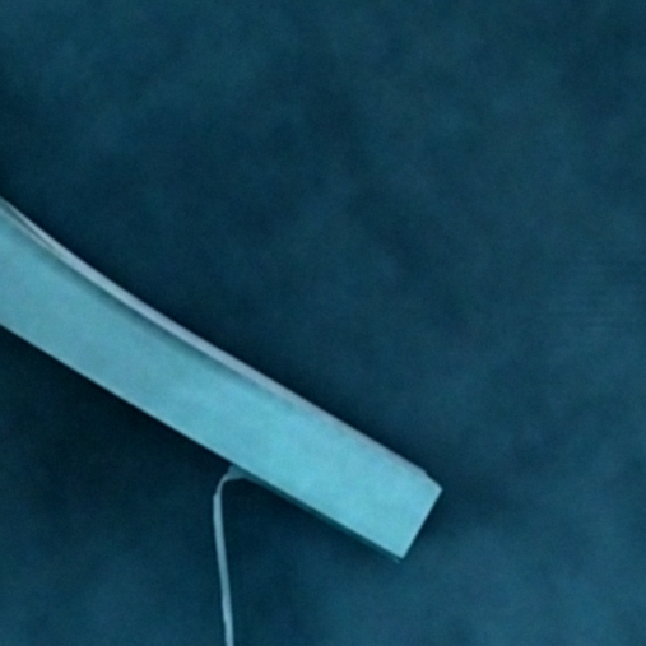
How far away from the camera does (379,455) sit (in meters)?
0.124

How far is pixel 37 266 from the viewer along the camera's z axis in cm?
12.5

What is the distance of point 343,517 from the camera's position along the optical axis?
0.124m

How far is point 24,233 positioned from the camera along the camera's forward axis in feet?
0.409

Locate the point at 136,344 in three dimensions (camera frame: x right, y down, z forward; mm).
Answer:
(-18, 2, 124)

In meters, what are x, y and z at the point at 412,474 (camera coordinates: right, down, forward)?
(0.009, 0.015, 0.124)

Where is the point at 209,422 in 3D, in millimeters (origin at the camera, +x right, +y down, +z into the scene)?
(-11, 10, 124)

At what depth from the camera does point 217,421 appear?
0.124 metres

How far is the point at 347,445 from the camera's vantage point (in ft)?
0.408

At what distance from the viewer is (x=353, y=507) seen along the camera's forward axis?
0.124m

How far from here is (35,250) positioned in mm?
125

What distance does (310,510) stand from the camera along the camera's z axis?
12.7 cm
